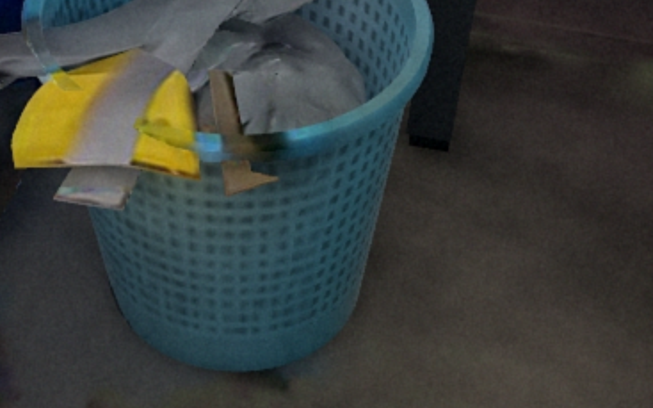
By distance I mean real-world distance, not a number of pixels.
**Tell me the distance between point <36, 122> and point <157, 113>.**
2.9 in

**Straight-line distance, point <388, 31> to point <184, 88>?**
7.6 in

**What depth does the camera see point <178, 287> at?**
38.0 in

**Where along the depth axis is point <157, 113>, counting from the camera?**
33.0 in

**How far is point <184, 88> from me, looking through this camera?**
33.9 in

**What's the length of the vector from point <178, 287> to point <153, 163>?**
6.9 in

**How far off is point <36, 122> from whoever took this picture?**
32.2 in

